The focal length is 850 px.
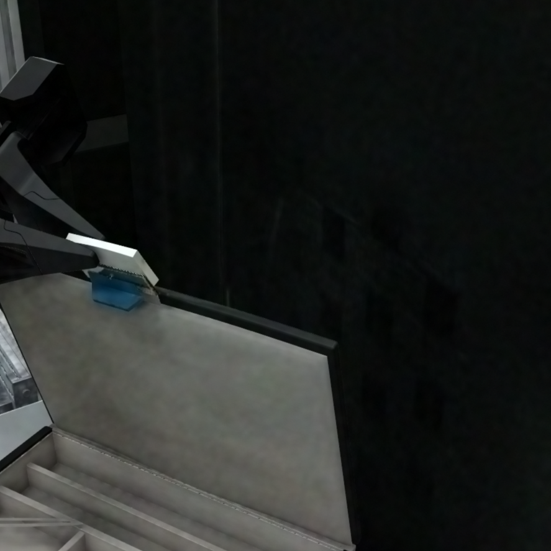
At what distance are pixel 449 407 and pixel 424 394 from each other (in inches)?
1.02

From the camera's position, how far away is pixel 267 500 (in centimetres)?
54.4

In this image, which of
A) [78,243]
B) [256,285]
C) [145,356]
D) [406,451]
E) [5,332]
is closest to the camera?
[78,243]

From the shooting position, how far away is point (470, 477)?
57.4 centimetres

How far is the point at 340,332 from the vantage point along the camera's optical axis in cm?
68.2

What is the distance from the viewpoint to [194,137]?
3.898 feet

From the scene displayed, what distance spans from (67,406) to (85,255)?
0.648 ft

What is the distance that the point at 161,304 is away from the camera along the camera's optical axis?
46.8 centimetres

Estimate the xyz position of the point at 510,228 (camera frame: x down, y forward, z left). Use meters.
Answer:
(-0.027, 0.494, -0.135)

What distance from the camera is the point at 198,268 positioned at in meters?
1.294

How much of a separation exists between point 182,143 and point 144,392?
74.8 cm

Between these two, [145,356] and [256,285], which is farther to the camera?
[256,285]

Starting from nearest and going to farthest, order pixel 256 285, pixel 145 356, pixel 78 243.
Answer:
pixel 78 243
pixel 145 356
pixel 256 285

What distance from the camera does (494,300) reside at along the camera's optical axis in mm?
519

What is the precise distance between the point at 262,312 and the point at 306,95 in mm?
227

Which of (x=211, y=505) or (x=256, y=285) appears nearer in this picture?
(x=211, y=505)

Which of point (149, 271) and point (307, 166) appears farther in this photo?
point (307, 166)

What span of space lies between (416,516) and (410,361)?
0.408 feet

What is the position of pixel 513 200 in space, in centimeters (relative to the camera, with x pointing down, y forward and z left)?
(-4.2, 48.8, -13.5)

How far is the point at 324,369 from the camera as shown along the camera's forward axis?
0.429 m

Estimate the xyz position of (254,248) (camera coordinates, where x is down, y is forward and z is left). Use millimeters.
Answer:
(-25, 786, 19)

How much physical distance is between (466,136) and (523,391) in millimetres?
156

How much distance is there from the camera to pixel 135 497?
0.616 m
